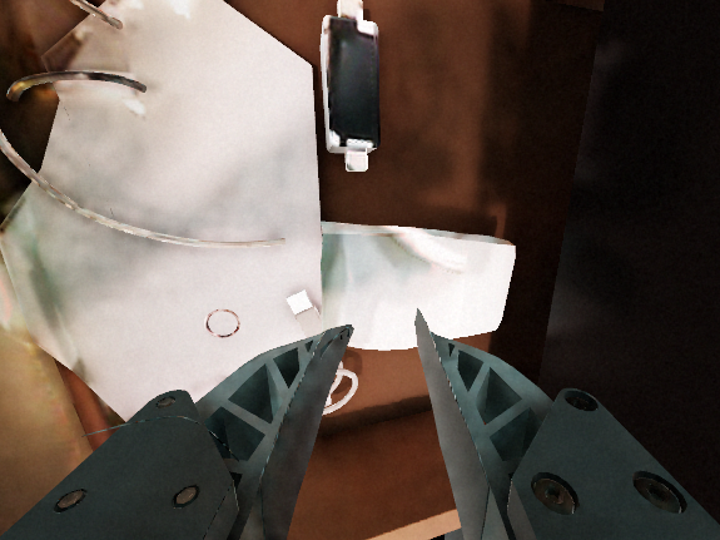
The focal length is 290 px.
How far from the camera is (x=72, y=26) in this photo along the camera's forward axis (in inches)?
6.40

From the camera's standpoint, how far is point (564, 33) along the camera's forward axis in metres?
0.20

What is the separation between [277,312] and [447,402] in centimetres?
15.0

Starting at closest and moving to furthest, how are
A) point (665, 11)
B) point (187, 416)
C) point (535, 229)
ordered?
point (187, 416) → point (665, 11) → point (535, 229)

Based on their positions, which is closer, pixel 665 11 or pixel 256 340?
pixel 665 11

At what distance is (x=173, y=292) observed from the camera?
0.625ft

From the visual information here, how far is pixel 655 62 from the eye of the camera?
82 millimetres

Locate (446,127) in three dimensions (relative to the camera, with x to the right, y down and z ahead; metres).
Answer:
(0.063, -0.101, 0.200)

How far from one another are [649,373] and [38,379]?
295mm

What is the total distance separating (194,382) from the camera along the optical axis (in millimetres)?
208

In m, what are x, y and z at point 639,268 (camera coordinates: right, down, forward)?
(0.097, -0.001, 0.089)

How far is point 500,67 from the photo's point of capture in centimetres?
19.5

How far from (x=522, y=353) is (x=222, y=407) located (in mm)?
276

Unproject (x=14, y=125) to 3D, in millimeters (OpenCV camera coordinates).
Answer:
(-168, -72, 170)

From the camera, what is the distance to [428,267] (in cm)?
15.8

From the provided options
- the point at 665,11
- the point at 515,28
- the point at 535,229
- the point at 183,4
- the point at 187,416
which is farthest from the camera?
the point at 535,229

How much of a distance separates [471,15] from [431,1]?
0.03 m

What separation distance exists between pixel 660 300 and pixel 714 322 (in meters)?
0.01

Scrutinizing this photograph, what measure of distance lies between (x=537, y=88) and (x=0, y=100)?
0.31 meters

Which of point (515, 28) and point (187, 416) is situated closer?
point (187, 416)

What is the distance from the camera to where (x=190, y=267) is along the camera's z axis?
0.617ft

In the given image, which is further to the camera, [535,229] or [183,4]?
[535,229]

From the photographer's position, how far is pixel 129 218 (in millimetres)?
178
